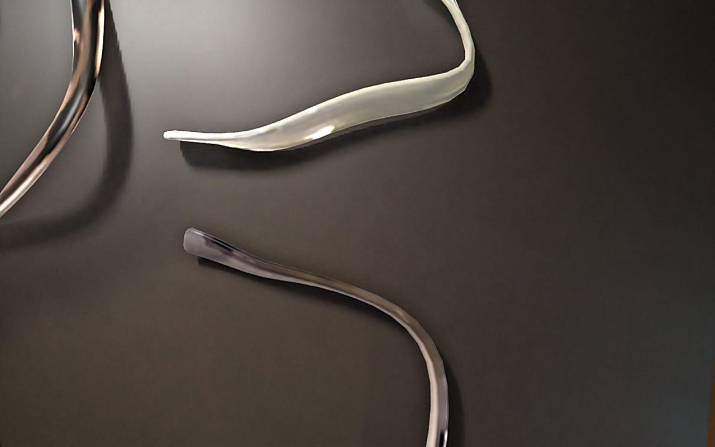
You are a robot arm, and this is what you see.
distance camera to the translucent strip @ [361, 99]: 15.2 centimetres.
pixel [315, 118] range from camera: 15.3 centimetres.
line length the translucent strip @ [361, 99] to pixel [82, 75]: 7.4 centimetres.
